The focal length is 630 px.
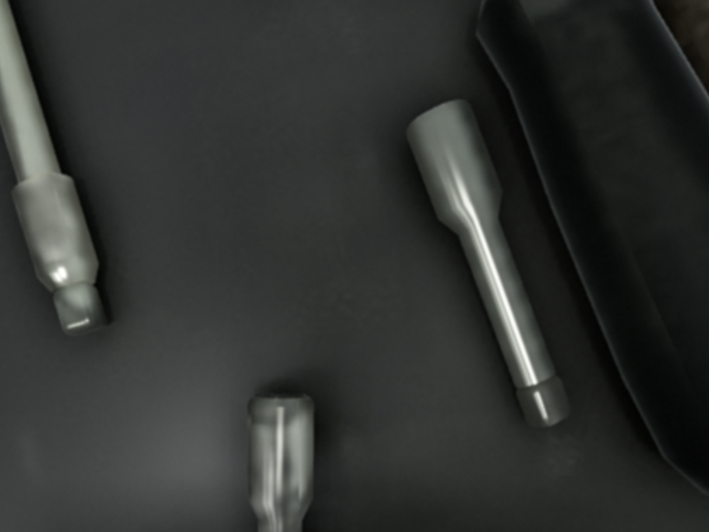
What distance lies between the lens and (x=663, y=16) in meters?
0.113

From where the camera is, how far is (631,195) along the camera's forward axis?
0.320 feet

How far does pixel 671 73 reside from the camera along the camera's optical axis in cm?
10.0

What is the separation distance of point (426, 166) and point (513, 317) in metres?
0.029

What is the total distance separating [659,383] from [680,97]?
0.131 feet

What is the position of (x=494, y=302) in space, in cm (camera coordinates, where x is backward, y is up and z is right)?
(-10.9, -0.7, 2.3)

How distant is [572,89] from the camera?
3.99 inches

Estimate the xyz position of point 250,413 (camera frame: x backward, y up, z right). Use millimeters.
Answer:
(-99, -24, -17)

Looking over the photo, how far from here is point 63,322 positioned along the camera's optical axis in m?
0.099

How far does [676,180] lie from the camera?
96 mm

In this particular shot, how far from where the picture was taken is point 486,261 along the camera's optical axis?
0.357 ft

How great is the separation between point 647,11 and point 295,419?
0.077 meters

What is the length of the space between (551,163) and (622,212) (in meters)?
0.014

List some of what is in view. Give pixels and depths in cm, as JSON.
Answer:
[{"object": "black handled driver", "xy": [666, 201], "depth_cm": 9.6}, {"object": "short silver extension bar", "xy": [455, 173], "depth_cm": 10.8}, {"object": "long silver bar", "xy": [62, 229], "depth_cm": 9.9}]

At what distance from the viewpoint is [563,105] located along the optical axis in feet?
0.336
